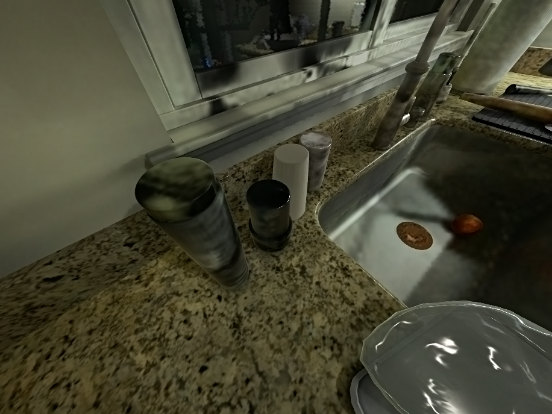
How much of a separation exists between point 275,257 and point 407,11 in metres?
0.808

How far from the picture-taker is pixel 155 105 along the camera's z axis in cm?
24.8

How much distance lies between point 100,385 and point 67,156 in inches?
12.26

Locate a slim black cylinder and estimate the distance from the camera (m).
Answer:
(526,91), 0.750 m

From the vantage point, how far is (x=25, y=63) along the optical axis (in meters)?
0.146

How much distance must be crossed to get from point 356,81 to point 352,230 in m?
0.461

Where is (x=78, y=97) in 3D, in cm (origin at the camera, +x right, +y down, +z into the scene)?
(-20.8, -11.6, 17.7)

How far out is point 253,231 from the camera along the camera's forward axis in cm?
33.6

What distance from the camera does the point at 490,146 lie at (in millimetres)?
653

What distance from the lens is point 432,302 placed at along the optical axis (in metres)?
0.526

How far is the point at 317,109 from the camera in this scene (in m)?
0.413

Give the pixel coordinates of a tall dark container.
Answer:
(194, 228)

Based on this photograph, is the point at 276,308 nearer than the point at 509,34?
Yes

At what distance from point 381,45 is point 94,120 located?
2.229ft

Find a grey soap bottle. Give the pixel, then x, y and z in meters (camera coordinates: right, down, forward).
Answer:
(437, 75), at (0.511, -0.421, 0.573)

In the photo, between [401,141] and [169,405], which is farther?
[401,141]

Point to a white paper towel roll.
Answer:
[513, 27]

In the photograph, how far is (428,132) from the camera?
72.4 centimetres

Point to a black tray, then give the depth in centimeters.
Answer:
(519,128), 61.3 centimeters

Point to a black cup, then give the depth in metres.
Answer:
(264, 226), 0.297 metres

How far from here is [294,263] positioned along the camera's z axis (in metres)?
0.354

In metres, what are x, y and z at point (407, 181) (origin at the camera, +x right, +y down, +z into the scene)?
(0.580, -0.118, 0.815)
